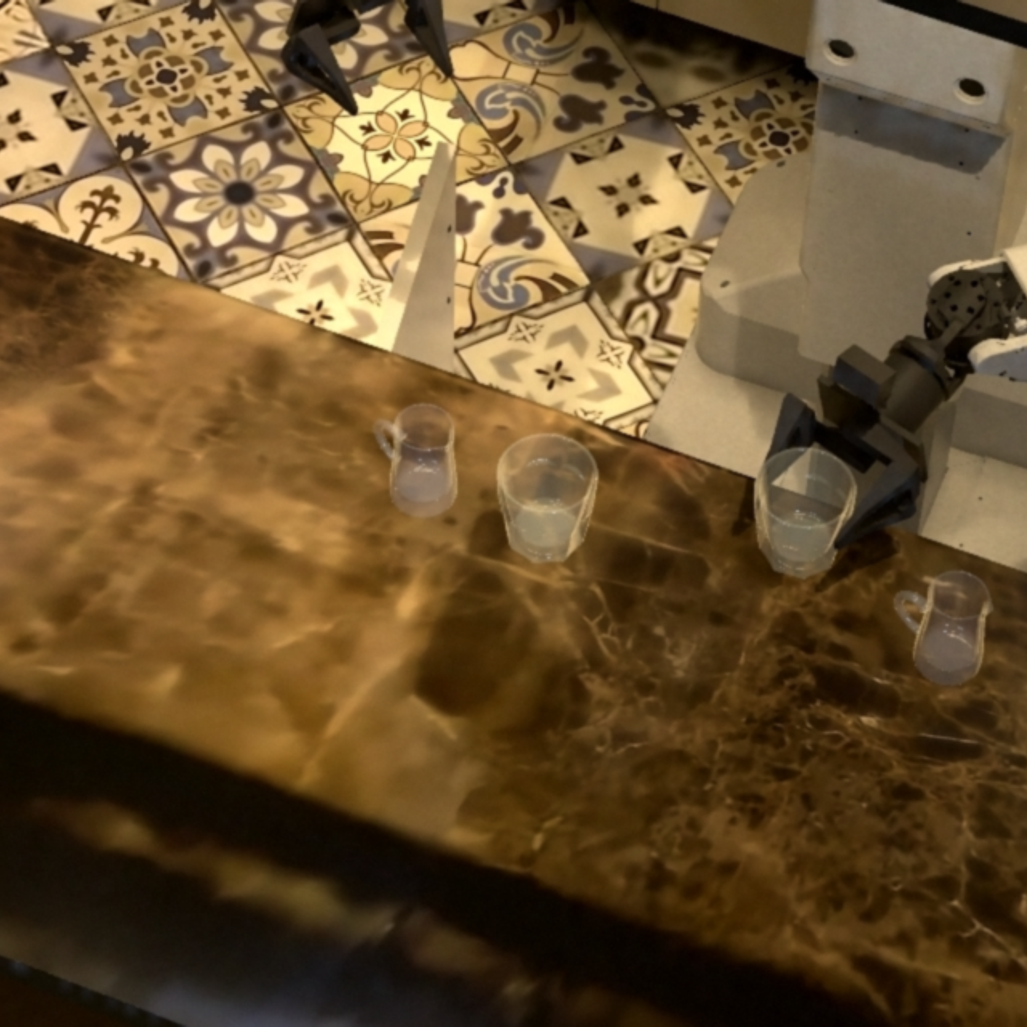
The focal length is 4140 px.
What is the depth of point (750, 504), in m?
3.36
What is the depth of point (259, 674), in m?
3.23
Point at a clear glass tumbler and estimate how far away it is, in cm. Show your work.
Position in the image: (795, 520)
Endpoints: (781, 572), (817, 449)
Span in the image = √((817 − 781)² + (572 − 449)²) = 128 px
True span ≈ 10.3 cm
Distance = focal length × true span / span in the image = 4140 × 10.3 / 128 = 333.1 cm
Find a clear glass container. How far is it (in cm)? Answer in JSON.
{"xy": [966, 608], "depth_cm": 325.3}
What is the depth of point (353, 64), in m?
4.96
